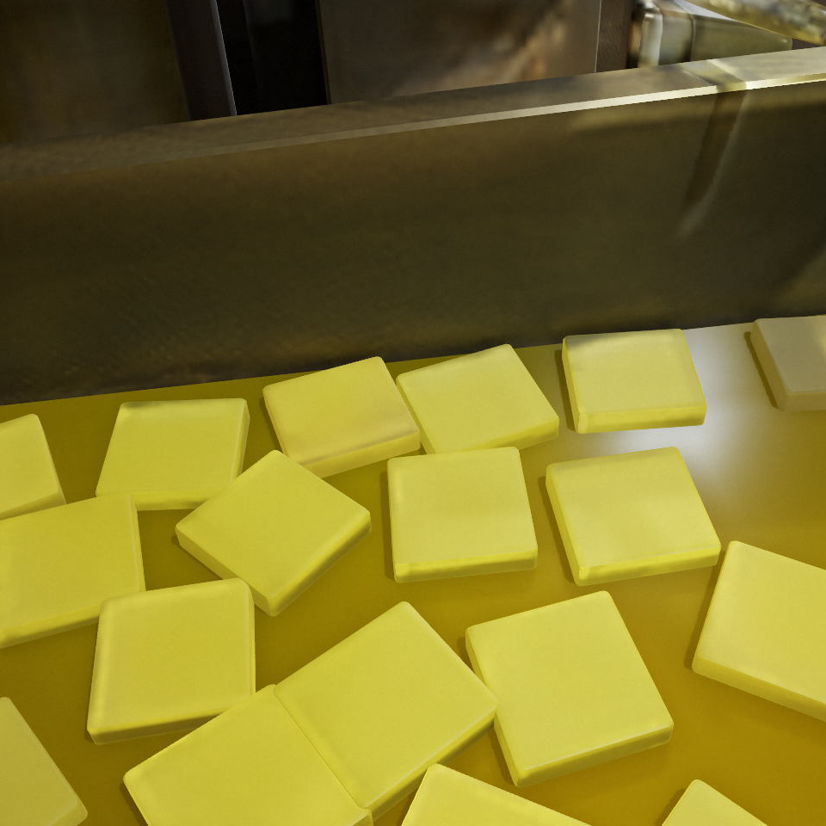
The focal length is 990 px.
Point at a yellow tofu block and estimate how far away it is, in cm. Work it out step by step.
Position in the image: (556, 721)
Edges: (545, 606), (594, 765)
Apparent size = √((594 - 545)² + (765 - 606)²) = 166 px
Physical size ≈ 5.4 cm
Depth = focal length · physical size / apparent size = 990 · 5.4 / 166 = 32.2 cm
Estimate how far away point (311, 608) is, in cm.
34.6
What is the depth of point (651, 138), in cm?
38.2
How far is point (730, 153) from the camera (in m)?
0.392
